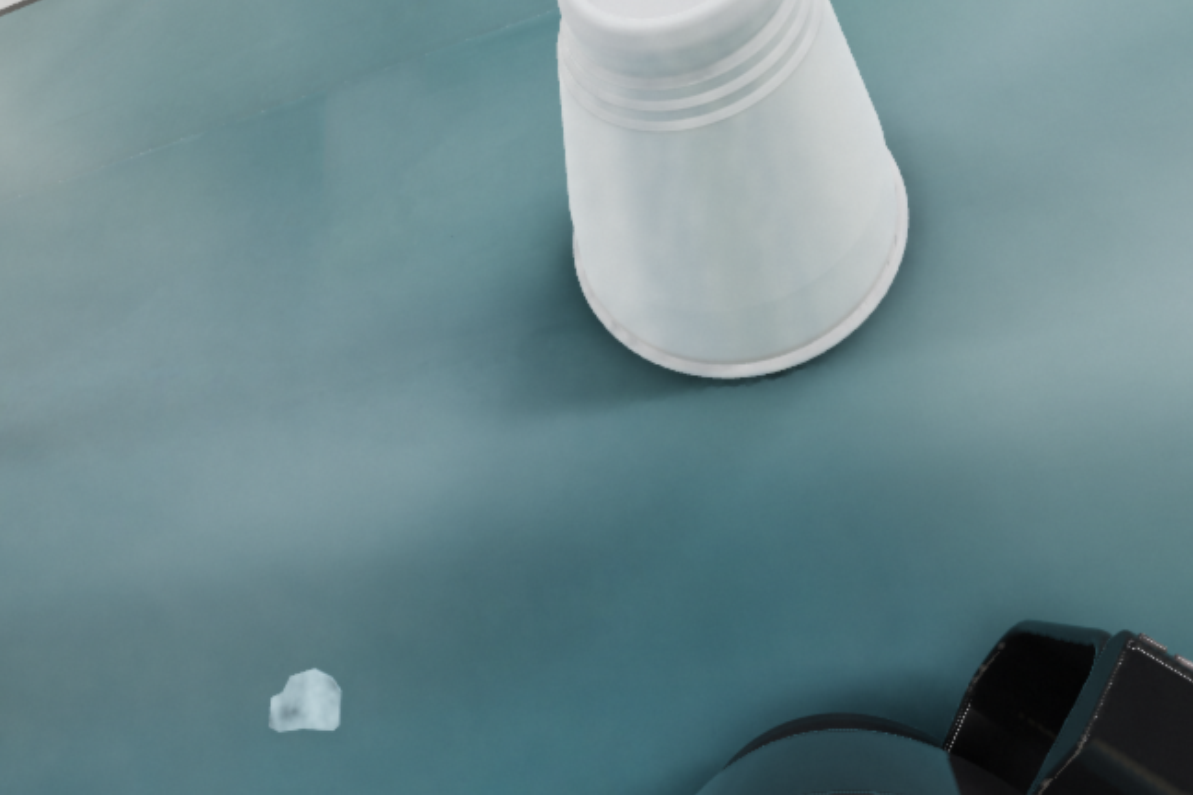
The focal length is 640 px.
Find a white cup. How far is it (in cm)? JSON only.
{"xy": [803, 197], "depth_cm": 10.7}
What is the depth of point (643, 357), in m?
0.155
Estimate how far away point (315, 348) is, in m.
0.183
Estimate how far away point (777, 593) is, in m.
0.129
